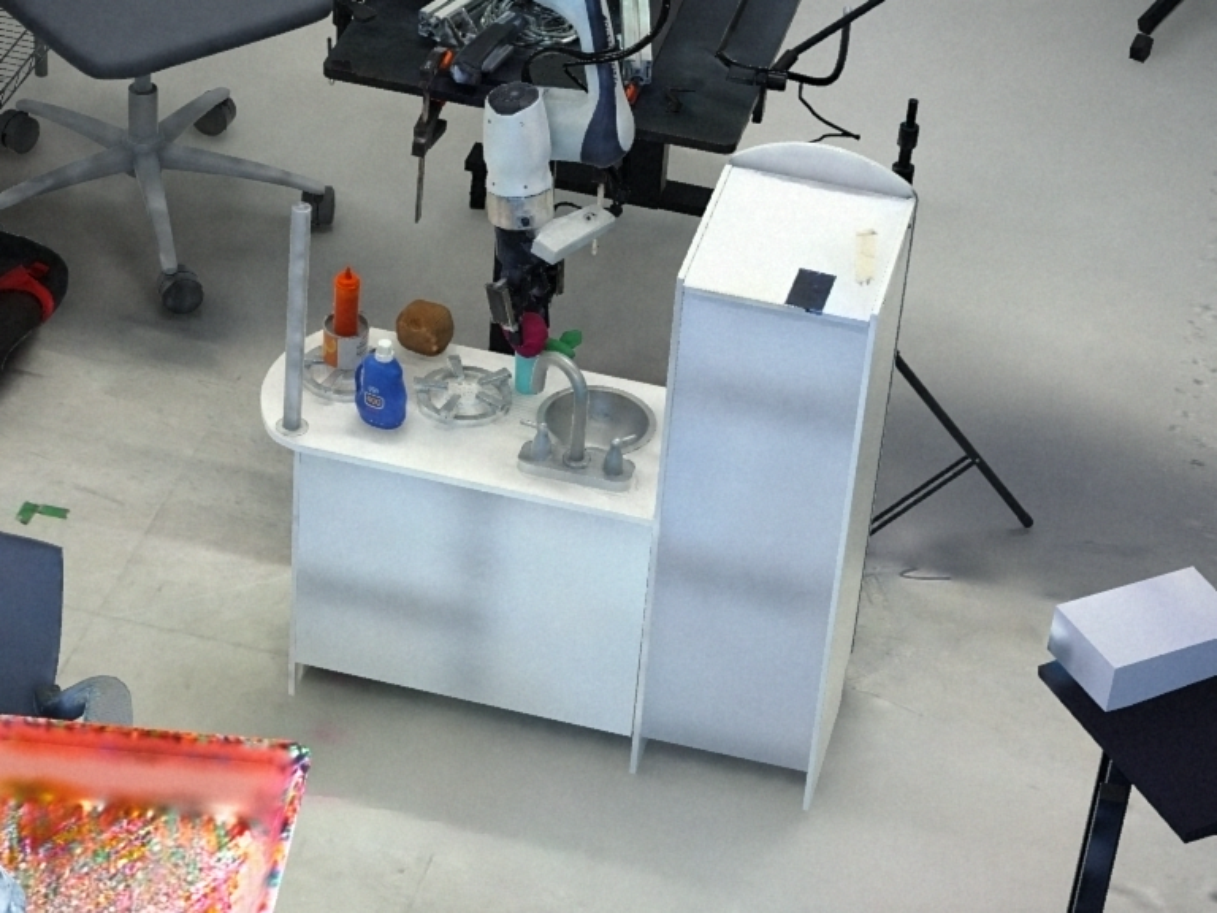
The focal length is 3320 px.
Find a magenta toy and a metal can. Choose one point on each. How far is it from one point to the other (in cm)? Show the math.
Magenta toy: pixel (539, 344), depth ≈ 447.4 cm
Metal can: pixel (355, 352), depth ≈ 454.4 cm
Offset in the image plane ≈ 25.3 cm
Depth offset = 454.4 − 447.4 = 7.0 cm
Straight-line distance = √(offset in the image plane² + depth offset²) = √(25.3² + 7.0²) = 26.3 cm
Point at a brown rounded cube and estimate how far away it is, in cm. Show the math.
Location: (430, 322)
Edge pixels: (396, 318), (453, 337)
Size in pixels = √((453 − 396)² + (337 − 318)²) = 60 px
Real size ≈ 8.3 cm
Distance from the camera = focal length × real size ÷ size in pixels = 3320 × 8.3 ÷ 60 = 459.3 cm
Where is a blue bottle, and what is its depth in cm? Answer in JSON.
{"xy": [389, 397], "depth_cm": 445.5}
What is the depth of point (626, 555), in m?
4.430
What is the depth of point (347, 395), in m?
4.532
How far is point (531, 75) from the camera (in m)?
4.656
